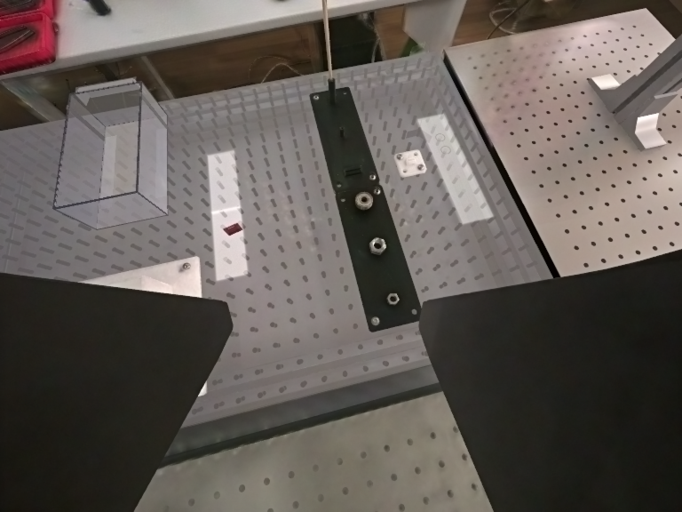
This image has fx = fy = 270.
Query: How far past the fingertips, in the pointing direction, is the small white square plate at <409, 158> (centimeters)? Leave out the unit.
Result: 34.7
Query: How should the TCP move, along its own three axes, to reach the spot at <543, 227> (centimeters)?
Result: 28.7 to the right / 8.6 down / 27.4 forward
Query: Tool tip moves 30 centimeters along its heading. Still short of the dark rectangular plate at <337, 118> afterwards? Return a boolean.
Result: True
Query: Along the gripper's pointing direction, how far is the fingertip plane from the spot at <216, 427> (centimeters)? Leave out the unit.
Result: 12.3
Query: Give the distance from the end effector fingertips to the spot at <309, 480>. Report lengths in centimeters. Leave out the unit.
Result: 27.2
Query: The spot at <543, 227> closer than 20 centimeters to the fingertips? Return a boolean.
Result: False
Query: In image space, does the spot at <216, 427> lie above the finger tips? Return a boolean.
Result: False
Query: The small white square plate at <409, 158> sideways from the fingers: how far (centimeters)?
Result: 10.7 to the right
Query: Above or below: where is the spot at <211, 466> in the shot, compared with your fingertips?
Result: Below
